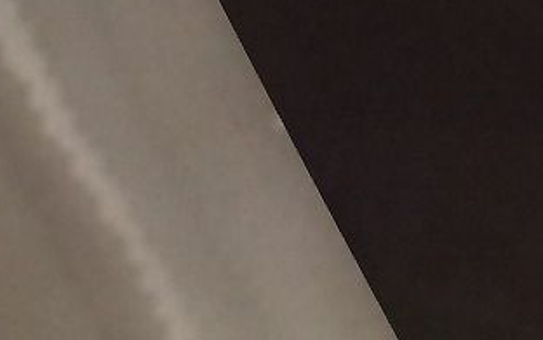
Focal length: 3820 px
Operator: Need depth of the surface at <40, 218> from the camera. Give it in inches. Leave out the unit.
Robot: 24.2
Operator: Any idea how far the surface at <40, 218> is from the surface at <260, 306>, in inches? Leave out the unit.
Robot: 1.5
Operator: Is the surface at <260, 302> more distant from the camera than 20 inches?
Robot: yes
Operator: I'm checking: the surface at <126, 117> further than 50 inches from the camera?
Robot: no
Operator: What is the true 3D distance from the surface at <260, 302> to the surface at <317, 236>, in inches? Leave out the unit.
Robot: 0.7
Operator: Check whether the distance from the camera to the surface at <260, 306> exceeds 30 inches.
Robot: no
